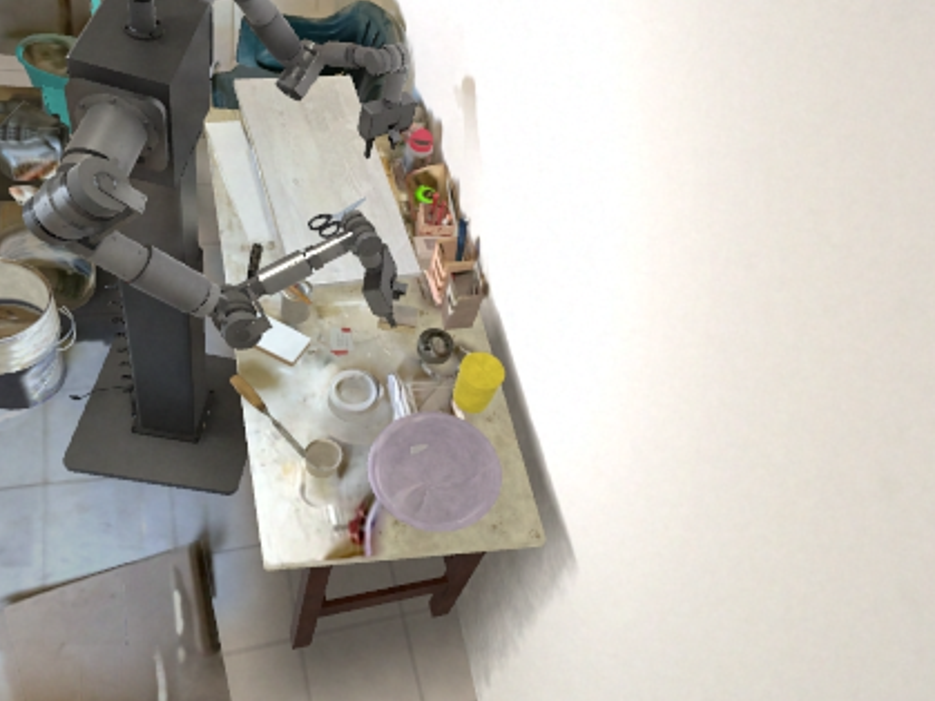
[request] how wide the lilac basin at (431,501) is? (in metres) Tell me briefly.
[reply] 0.29 metres
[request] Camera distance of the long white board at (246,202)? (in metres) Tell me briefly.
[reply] About 2.16 metres.
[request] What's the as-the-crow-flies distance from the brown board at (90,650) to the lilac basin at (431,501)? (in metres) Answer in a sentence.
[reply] It comes to 1.10 metres.
